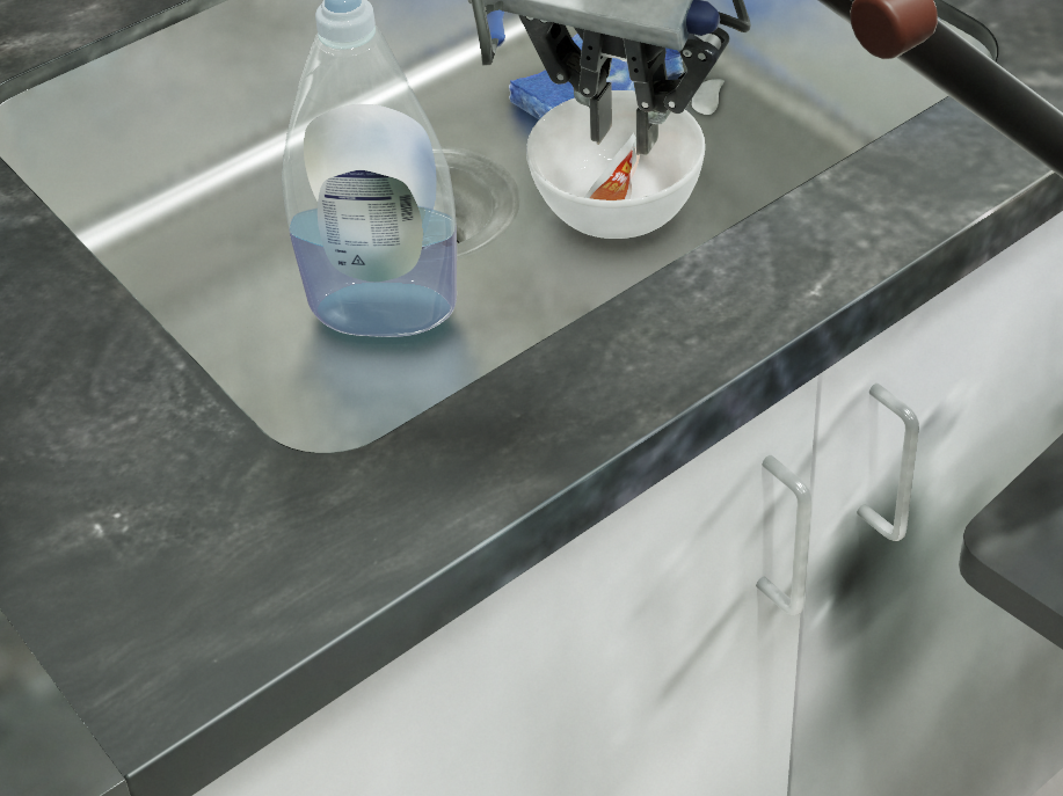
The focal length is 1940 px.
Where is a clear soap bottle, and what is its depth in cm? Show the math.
Position in the image: (377, 143)
Edge pixels: (282, 195), (449, 171)
Apparent size = √((449 − 282)² + (195 − 171)²) = 169 px
Real size ≈ 10.3 cm
Depth = focal length × real size / apparent size = 1940 × 10.3 / 169 = 118.2 cm
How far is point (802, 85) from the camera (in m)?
1.379
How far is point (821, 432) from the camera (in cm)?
108.2
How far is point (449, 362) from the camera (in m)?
1.204
